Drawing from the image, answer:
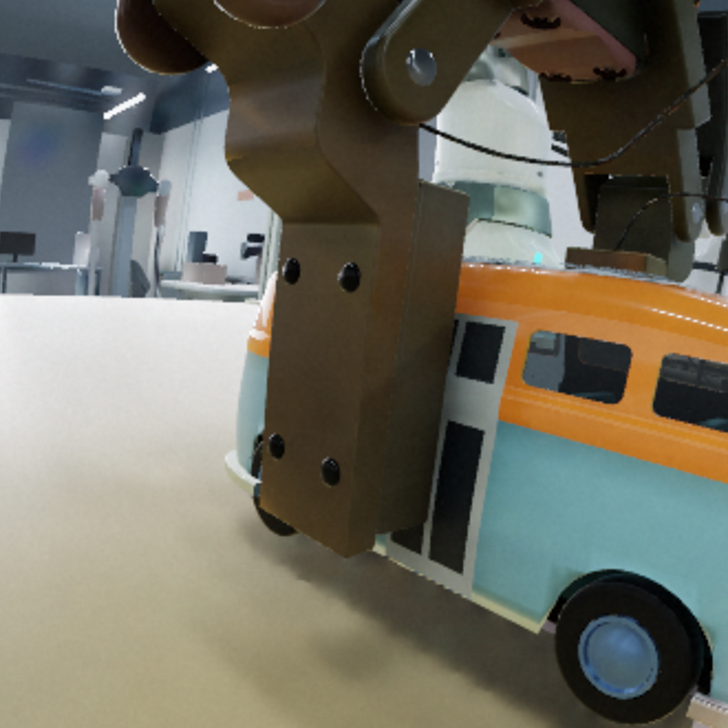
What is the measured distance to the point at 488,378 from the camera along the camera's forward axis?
0.267ft

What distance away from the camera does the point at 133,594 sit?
0.104 meters

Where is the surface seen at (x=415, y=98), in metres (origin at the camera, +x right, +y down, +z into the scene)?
(0.005, -0.029, 0.065)

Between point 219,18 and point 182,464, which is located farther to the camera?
point 182,464

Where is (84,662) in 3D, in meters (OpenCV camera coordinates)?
(-0.042, 0.043, 0.081)

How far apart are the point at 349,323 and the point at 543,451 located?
28 mm

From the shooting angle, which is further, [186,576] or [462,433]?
[186,576]

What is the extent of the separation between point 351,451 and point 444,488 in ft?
0.058

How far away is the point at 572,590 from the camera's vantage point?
0.080 meters

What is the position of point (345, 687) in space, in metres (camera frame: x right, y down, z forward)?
(-0.004, 0.047, 0.084)

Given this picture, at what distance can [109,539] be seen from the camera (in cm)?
12.5

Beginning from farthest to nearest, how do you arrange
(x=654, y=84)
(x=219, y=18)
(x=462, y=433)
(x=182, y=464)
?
1. (x=182, y=464)
2. (x=654, y=84)
3. (x=462, y=433)
4. (x=219, y=18)

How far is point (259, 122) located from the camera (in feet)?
0.233

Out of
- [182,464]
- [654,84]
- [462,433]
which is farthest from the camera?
[182,464]

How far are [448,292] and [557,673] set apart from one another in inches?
2.48

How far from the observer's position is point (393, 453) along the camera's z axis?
0.260 feet

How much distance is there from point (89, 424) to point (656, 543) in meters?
0.200

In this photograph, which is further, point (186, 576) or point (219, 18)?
point (186, 576)

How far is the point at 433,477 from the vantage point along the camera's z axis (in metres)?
0.088

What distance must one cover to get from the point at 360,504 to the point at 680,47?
0.326 feet

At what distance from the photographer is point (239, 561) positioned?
0.404ft

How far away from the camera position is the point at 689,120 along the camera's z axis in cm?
10.6

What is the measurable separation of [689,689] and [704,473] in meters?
0.026
